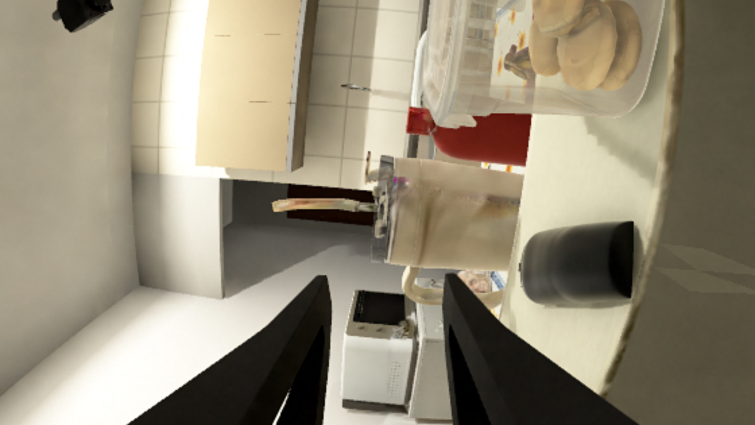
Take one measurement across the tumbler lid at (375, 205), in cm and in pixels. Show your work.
Real size ≈ 9.9 cm
Endpoints: (371, 262), (380, 155)
Apparent size = √((380 - 371)² + (262 - 155)²) = 107 px
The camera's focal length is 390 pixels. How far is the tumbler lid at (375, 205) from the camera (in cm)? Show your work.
Depth = focal length × real size / apparent size = 390 × 9.9 / 107 = 36.1 cm
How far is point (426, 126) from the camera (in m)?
0.428
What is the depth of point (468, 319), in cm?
8.1
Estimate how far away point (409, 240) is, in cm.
33.7
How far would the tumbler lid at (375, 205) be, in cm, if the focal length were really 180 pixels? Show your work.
Depth = focal length × real size / apparent size = 180 × 9.9 / 107 = 16.7 cm
